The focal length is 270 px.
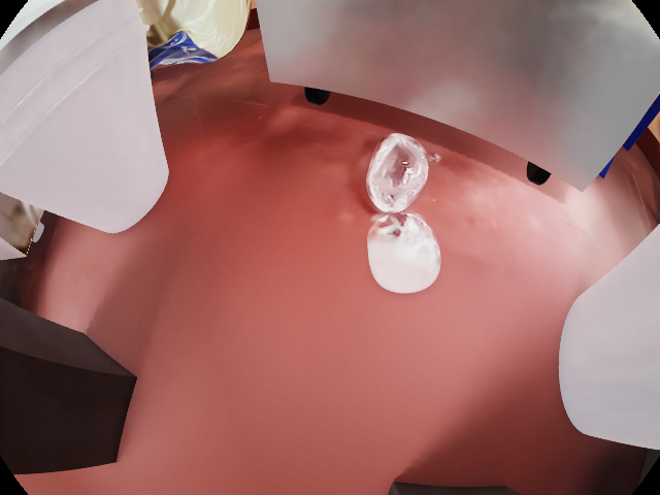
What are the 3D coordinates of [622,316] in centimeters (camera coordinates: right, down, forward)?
(28.1, 6.6, 14.1)

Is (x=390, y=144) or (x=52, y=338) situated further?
(x=390, y=144)

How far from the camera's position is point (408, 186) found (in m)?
0.348

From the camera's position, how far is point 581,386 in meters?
0.178

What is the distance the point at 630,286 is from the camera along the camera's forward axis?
141 mm

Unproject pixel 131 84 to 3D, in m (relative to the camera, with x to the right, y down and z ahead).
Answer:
(-0.233, -0.192, 0.213)

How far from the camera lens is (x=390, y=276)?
293 mm

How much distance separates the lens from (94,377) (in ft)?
0.596

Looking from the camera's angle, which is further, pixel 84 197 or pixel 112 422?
pixel 84 197

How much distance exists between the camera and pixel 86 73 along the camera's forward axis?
0.141 meters

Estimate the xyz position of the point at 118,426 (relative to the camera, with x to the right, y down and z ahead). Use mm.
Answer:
(-265, 223, 207)

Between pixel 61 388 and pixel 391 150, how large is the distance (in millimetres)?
512

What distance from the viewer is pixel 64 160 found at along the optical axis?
0.177 meters

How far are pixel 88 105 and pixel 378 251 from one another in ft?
1.203

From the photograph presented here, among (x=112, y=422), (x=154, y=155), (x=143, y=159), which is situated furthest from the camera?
(x=154, y=155)

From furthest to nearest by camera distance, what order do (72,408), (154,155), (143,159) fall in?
(154,155) > (143,159) > (72,408)

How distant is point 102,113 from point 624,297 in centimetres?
57.1

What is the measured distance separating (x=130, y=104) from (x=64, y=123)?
95 mm

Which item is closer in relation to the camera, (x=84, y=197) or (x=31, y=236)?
(x=84, y=197)

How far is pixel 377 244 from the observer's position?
31.4cm

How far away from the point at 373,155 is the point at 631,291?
0.383 meters

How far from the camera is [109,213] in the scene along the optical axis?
29.8 cm

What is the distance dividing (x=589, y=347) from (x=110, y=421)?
0.555m
